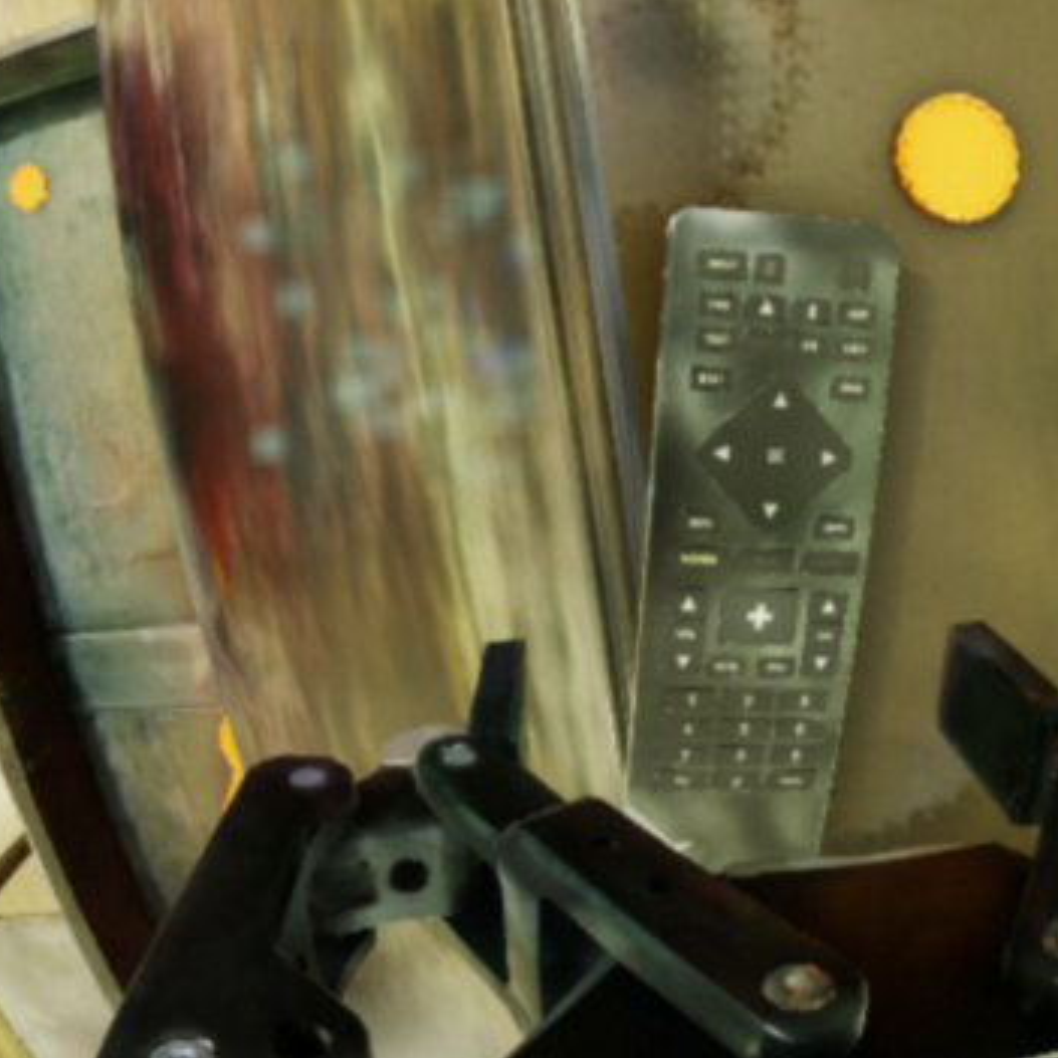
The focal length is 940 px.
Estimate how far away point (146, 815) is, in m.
0.650
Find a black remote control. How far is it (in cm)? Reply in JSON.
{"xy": [800, 342], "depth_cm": 19.8}
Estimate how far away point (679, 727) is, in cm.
21.1
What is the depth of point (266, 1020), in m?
0.064
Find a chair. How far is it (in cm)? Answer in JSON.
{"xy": [61, 1026], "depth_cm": 95.3}
